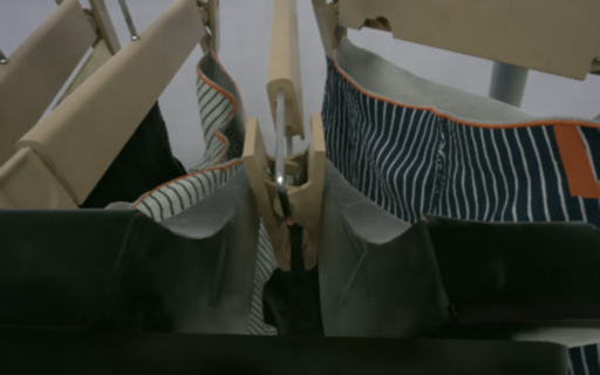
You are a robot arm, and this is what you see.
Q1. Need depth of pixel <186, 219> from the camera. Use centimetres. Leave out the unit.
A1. 8.3

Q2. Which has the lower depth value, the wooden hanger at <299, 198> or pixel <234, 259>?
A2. pixel <234, 259>

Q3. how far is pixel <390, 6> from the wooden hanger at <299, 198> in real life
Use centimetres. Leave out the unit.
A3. 15.4

